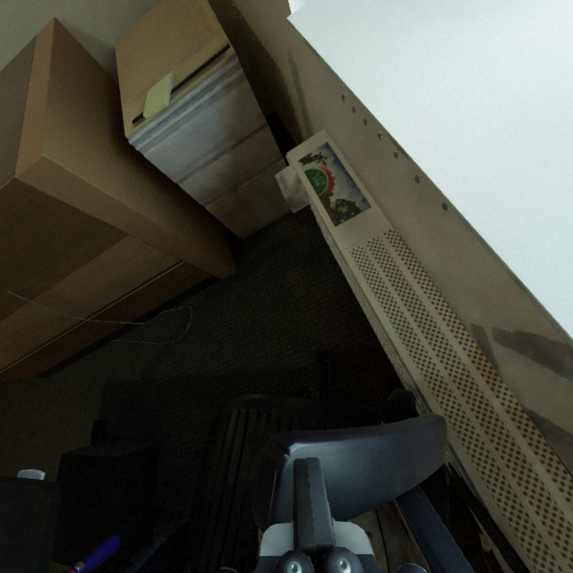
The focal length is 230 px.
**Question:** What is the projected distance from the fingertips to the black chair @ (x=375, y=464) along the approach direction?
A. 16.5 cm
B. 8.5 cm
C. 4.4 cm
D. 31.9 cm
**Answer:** C. 4.4 cm

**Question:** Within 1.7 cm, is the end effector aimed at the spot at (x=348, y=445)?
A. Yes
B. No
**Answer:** B. No

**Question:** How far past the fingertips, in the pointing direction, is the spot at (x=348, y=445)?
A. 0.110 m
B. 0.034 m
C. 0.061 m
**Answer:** B. 0.034 m

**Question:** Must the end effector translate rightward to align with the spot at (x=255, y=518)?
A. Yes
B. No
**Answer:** B. No

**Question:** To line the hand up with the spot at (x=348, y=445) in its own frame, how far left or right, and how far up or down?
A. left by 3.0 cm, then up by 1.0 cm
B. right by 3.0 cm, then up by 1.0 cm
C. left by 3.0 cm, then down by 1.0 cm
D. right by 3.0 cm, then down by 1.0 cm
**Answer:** D. right by 3.0 cm, then down by 1.0 cm

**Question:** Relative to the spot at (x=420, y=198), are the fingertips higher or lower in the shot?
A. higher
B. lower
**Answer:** B. lower

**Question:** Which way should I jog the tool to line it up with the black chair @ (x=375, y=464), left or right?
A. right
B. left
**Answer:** A. right

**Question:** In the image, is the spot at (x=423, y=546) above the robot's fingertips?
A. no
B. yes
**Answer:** A. no

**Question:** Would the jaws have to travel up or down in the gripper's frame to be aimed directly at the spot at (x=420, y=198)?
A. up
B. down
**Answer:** A. up

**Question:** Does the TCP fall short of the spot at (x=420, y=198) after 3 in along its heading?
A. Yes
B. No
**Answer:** A. Yes

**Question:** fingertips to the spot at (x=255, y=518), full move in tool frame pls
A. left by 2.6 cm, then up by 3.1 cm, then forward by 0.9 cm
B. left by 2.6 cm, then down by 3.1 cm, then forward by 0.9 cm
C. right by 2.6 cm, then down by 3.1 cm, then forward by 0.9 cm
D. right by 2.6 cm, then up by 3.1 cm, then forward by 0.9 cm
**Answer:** B. left by 2.6 cm, then down by 3.1 cm, then forward by 0.9 cm

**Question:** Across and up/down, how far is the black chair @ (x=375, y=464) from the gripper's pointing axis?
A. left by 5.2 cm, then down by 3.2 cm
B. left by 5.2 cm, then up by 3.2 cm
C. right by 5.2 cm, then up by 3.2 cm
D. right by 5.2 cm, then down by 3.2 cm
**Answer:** D. right by 5.2 cm, then down by 3.2 cm

